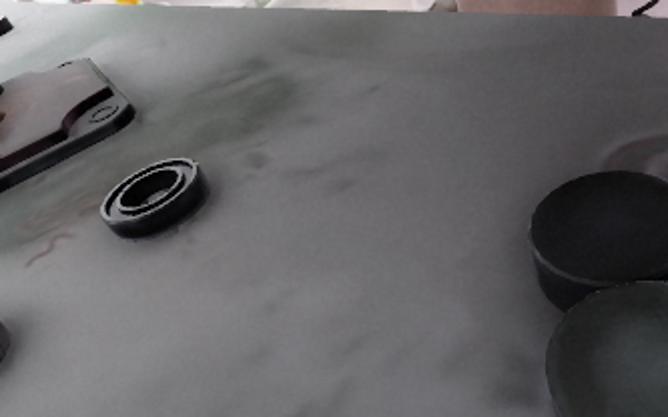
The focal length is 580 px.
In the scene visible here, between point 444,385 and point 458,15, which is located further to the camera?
point 458,15

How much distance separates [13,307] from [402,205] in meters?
0.122

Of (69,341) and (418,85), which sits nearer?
(69,341)

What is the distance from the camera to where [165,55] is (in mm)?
348

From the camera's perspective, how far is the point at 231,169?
21.5 cm

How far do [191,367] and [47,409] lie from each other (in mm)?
36

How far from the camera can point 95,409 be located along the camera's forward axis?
147 millimetres

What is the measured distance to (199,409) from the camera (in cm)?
13.5

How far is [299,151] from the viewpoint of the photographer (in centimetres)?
20.8

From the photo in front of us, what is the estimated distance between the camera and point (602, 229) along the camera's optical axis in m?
0.111

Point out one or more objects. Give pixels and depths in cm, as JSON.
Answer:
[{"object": "black disc", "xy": [602, 377], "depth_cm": 8.8}]

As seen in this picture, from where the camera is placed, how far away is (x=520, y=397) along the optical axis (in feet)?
0.345

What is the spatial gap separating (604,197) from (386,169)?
2.99 inches

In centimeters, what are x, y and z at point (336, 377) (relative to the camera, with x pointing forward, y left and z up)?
(12.6, -0.1, -3.6)

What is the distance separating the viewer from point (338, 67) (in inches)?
10.02

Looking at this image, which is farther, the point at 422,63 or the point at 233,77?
the point at 233,77

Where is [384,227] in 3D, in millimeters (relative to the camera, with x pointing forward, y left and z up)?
(159, -14, -5)

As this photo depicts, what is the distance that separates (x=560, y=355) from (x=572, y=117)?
0.312ft
